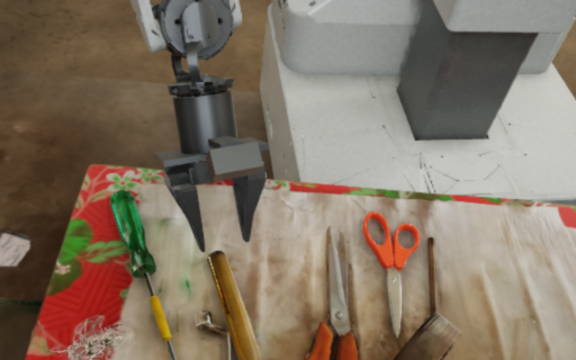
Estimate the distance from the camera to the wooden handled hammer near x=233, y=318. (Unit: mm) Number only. 608
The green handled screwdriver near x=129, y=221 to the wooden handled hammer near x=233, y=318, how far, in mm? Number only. 160
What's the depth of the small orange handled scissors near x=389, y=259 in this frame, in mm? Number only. 686
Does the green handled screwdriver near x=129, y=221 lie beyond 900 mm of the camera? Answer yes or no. no
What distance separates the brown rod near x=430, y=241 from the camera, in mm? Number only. 713
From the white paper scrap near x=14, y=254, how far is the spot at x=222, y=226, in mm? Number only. 485
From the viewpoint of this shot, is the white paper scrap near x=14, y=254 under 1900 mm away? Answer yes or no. yes
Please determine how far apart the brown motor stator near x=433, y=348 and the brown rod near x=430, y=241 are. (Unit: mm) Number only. 204
